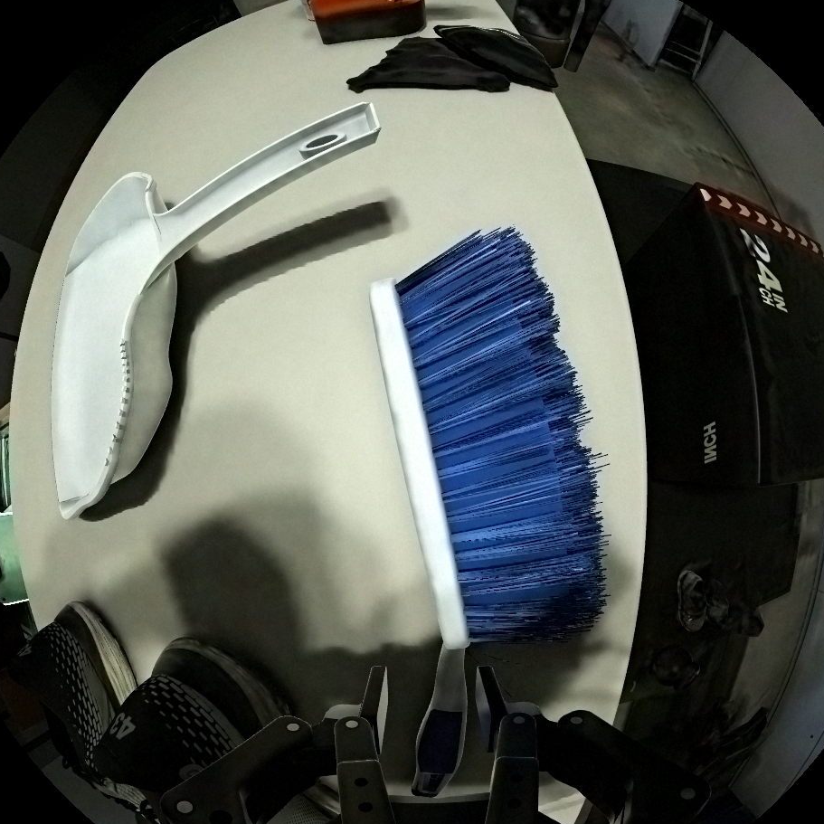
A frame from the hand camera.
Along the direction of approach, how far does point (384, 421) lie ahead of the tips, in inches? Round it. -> 1 in ahead.
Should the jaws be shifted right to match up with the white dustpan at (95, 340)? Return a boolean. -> False
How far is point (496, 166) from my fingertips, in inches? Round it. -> It's 11 in.
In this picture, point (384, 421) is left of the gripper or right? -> Easy: left.
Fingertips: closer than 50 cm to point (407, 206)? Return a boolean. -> True
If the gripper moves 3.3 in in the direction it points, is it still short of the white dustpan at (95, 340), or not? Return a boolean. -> False
